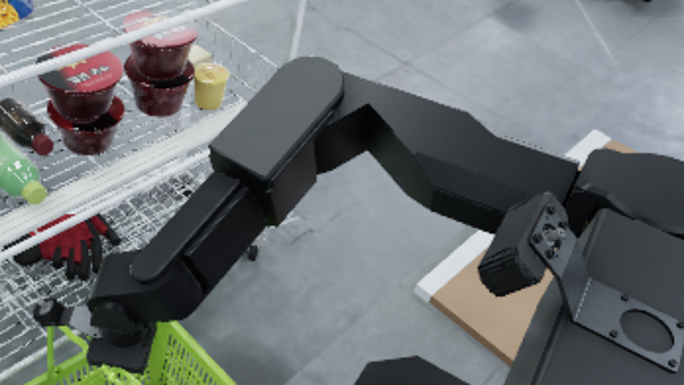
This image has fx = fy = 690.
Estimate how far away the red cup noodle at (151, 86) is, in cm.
118.3
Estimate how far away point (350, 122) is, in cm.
75.3
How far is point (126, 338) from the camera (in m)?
0.78
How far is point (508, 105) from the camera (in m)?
2.09
